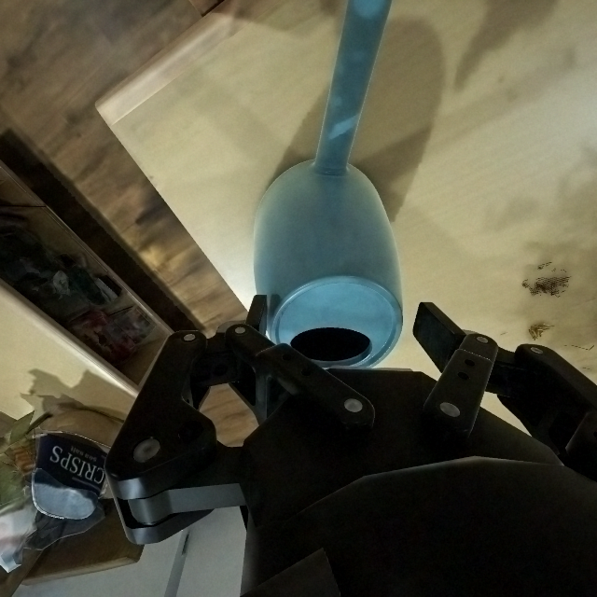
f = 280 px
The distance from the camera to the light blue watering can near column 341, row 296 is 0.15 meters.
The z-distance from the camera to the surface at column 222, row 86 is 0.24 meters.
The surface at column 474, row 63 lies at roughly 0.23 meters from the camera.
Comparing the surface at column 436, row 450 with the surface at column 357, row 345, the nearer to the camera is the surface at column 436, row 450.
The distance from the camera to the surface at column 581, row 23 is 0.22 meters.
